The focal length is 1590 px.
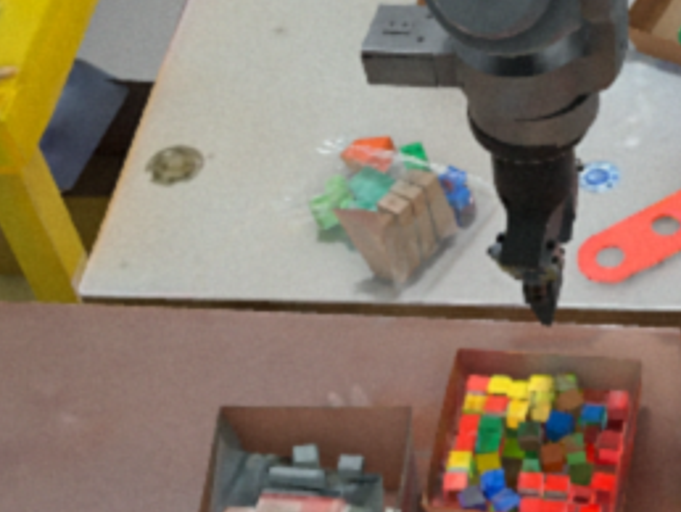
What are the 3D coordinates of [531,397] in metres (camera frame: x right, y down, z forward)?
(0.128, 0.094, 1.058)

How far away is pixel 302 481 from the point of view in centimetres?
102.0

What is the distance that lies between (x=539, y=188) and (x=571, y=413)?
199mm

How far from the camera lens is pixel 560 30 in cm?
80.1

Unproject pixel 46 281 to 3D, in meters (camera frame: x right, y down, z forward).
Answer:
(-0.227, 0.021, 1.272)

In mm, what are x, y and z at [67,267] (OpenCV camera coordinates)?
(-209, 11, 1264)

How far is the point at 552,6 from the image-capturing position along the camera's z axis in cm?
79.3

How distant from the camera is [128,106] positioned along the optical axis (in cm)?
172.4

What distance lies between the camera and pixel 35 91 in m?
1.193

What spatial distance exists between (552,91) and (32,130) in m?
0.475

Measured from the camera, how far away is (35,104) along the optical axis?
3.912 ft

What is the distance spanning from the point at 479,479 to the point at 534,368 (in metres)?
0.094

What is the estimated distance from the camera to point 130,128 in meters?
1.747

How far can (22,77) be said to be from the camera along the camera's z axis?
1183 mm

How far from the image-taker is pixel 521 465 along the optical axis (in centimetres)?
103.4
